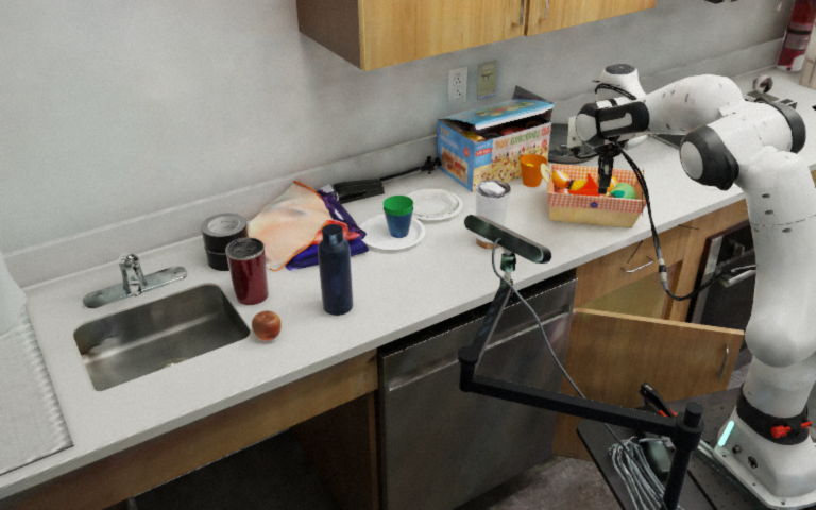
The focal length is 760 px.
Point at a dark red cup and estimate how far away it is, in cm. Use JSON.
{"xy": [245, 266], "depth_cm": 172.8}
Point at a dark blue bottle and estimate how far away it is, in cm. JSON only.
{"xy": [341, 291], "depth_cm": 172.3}
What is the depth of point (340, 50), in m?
1.76
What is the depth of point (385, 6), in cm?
163.1
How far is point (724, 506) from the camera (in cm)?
146.0
